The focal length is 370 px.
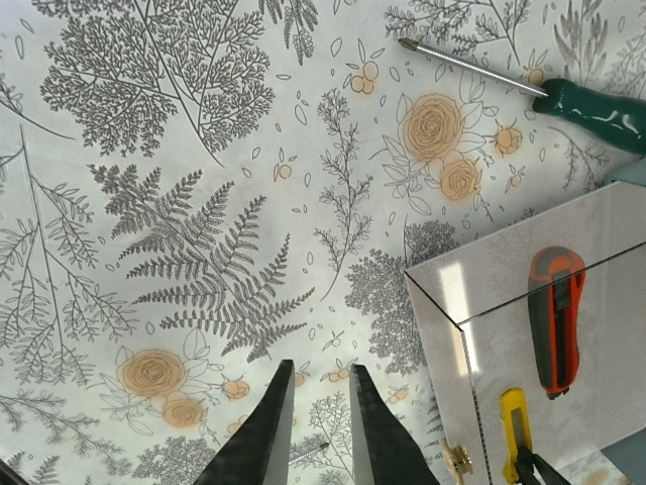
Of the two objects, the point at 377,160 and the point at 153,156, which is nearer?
the point at 153,156

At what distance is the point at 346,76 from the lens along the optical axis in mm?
201

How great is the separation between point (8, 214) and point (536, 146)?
31.3 cm

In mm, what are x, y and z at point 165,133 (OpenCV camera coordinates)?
(-82, -56, 191)

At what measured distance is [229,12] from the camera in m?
0.18

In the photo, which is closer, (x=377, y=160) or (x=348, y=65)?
(x=348, y=65)

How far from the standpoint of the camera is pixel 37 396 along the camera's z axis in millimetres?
233

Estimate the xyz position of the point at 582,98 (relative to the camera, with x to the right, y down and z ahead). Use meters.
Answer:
(0.152, -0.084, 0.216)

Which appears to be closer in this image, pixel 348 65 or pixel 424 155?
pixel 348 65

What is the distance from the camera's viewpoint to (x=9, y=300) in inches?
8.10

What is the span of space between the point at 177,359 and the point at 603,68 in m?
0.34

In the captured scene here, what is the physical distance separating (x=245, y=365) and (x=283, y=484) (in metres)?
0.13

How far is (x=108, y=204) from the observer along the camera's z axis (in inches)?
7.81

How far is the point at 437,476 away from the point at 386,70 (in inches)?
14.83

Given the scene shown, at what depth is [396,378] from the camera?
301 mm

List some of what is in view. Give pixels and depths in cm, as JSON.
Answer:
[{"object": "red utility knife", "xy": [560, 324], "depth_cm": 29.3}, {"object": "long green screwdriver", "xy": [583, 103], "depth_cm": 21.7}, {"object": "yellow utility knife", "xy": [516, 403], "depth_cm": 32.1}]

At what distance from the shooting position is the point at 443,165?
23.6 cm

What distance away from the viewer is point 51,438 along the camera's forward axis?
0.25 meters
